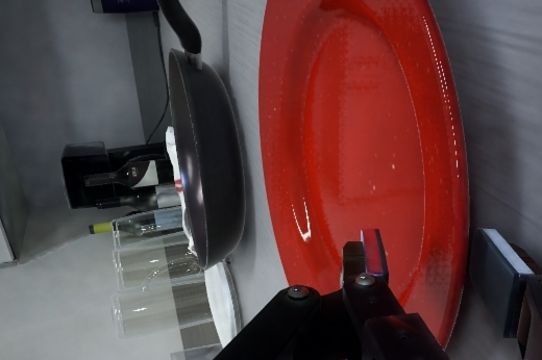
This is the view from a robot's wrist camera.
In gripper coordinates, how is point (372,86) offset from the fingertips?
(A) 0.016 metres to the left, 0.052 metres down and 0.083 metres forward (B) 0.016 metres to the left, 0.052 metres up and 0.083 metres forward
(B) 0.016 metres to the left, 0.052 metres up and 0.083 metres forward
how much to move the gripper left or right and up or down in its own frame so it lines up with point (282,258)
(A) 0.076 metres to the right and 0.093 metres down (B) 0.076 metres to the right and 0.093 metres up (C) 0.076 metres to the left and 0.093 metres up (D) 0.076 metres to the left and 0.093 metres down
(D) 0.076 metres to the left and 0.093 metres down
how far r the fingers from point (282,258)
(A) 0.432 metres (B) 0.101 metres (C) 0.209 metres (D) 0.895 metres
(C) 0.209 metres
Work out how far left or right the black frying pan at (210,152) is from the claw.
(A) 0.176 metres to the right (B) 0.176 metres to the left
(B) 0.176 metres to the left
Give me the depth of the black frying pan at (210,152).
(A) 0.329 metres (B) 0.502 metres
(B) 0.502 metres
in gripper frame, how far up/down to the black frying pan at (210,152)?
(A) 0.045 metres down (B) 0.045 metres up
(A) 0.045 metres down
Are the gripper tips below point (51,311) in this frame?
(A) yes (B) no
(B) no
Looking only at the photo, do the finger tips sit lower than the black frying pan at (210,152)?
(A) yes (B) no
(A) yes
